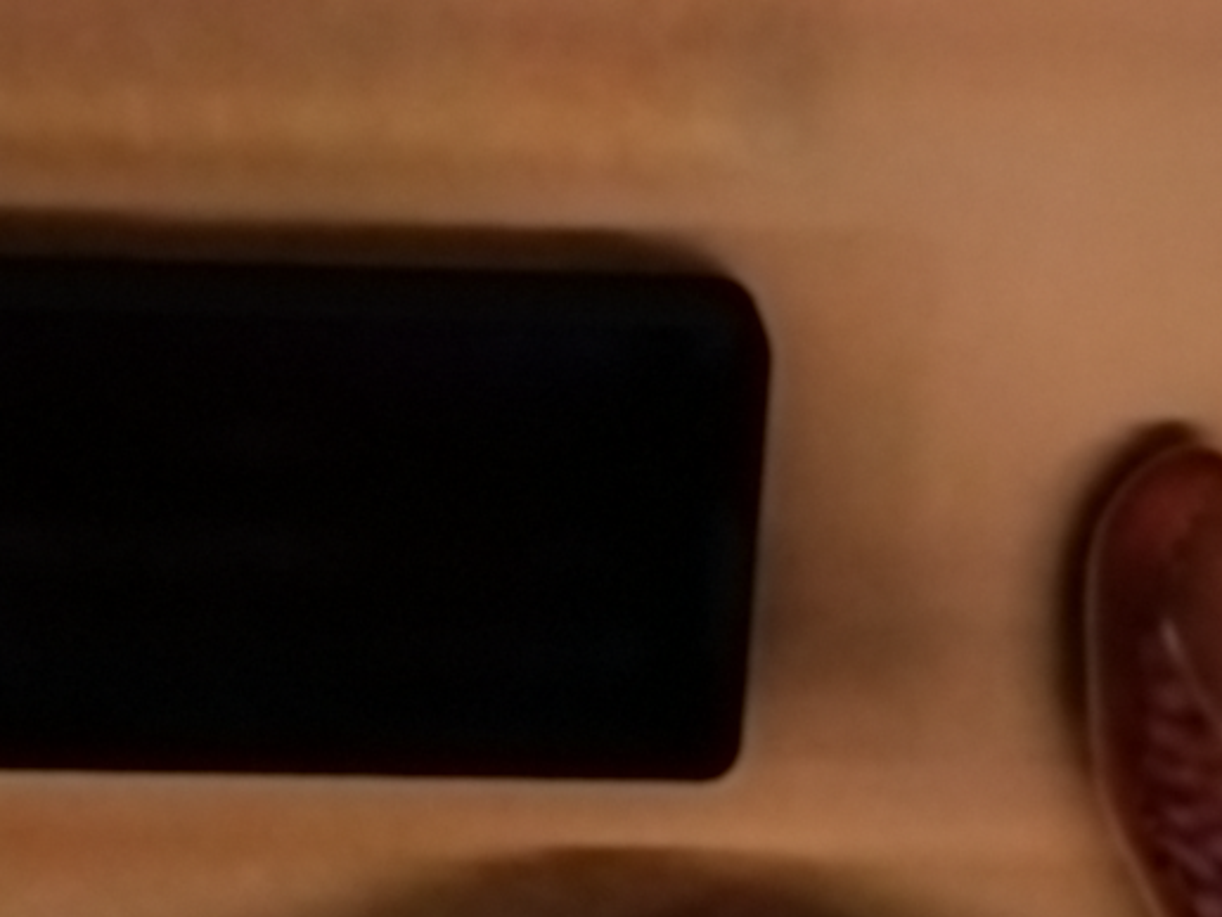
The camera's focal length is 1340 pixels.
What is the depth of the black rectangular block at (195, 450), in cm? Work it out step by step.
Physical span ≈ 6.7 cm
Edges: (187, 774), (201, 260)
Span in the image = sqrt((201 - 187)^2 + (774 - 260)^2) = 514 px
Distance = focal length * physical span / span in the image = 1340 * 6.7 / 514 = 17.5 cm
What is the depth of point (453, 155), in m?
0.17
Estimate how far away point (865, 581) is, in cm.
19.8
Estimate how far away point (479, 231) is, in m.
0.18
